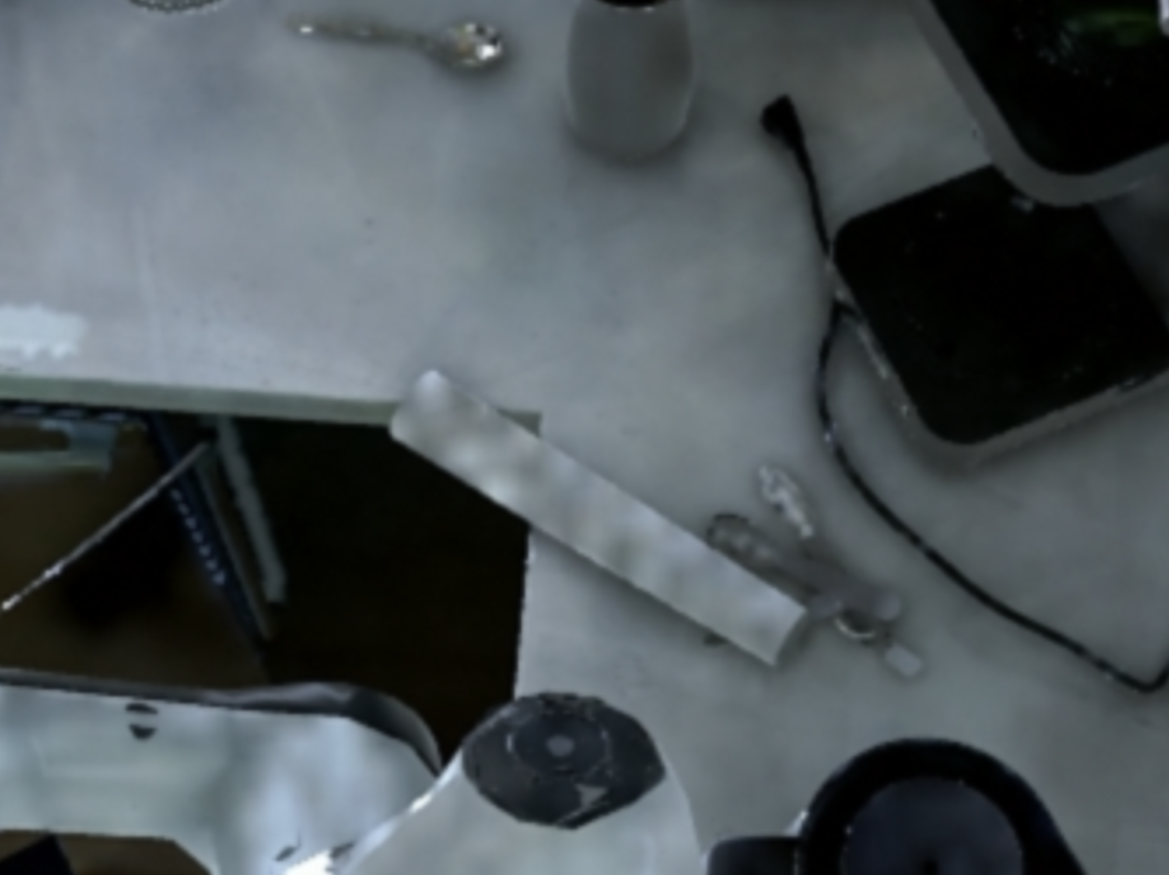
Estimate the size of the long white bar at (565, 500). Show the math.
Physical size ≈ 28.7 cm
Edge pixels: (403, 397), (794, 646)
Size in the image = √((794 − 403)² + (646 − 397)²) = 464 px
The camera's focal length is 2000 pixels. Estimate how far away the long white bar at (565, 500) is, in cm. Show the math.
Distance from the camera = focal length × physical size ÷ size in the image = 2000 × 28.7 ÷ 464 = 123.7 cm
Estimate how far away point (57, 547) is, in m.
1.549
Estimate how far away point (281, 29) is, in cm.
136.9
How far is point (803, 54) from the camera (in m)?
1.367
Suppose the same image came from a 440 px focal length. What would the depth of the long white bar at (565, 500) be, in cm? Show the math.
Distance from the camera = focal length × physical size ÷ size in the image = 440 × 28.7 ÷ 464 = 27.2 cm
